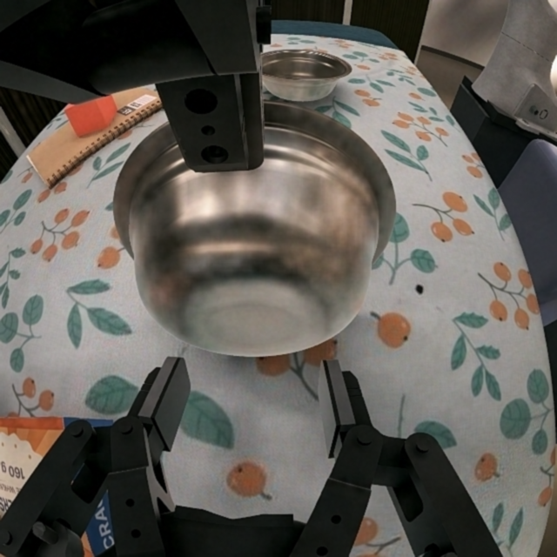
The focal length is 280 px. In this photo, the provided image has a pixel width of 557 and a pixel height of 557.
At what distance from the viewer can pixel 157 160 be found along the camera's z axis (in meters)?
0.088

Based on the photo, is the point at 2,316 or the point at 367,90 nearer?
the point at 2,316

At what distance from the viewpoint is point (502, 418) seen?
140 mm

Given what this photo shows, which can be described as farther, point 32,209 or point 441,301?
point 32,209

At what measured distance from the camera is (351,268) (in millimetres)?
87

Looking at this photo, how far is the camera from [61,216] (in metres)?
0.229

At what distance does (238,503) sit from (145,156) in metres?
0.180

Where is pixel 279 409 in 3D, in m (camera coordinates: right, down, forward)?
(0.001, 0.077, 0.154)

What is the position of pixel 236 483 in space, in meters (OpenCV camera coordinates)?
(-0.024, 0.118, 0.133)

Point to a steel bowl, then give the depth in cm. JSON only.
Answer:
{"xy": [310, 257], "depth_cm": 7.8}

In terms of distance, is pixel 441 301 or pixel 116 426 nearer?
pixel 116 426

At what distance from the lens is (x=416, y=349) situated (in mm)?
169

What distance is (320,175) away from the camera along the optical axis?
8.4 centimetres

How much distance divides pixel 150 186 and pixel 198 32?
0.265 feet

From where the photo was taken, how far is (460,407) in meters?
0.148

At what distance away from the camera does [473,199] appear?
23.6 centimetres

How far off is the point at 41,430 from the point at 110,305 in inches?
4.13

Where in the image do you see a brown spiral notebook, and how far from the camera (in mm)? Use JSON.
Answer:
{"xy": [137, 109], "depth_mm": 304}

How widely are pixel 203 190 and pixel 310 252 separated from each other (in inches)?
1.40
